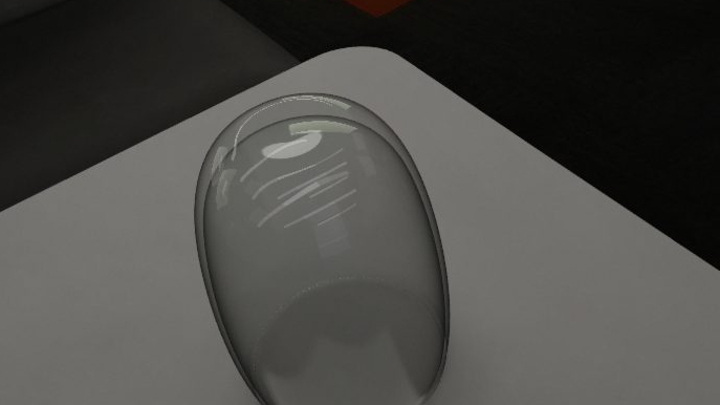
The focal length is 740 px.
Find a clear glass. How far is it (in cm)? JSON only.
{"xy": [350, 226], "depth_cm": 21.9}
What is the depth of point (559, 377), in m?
0.28
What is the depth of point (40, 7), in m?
1.16
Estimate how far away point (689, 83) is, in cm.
138.1
